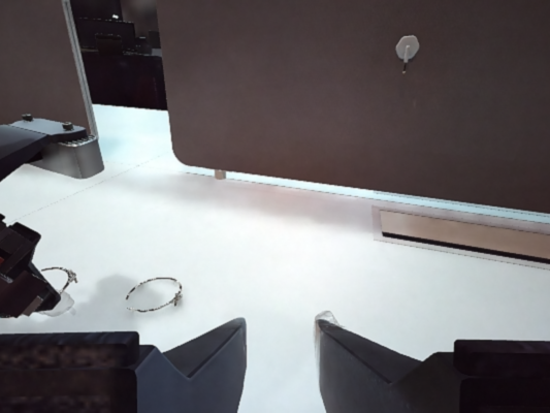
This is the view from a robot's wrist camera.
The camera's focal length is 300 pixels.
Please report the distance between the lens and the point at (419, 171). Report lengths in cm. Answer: 50.3
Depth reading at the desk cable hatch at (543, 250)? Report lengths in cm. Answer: 41.7
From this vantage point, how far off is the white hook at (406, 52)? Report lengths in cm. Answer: 43.3
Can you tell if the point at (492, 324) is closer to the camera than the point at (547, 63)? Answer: yep
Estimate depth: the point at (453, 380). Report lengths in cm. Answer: 3.4
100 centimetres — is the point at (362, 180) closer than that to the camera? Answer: yep
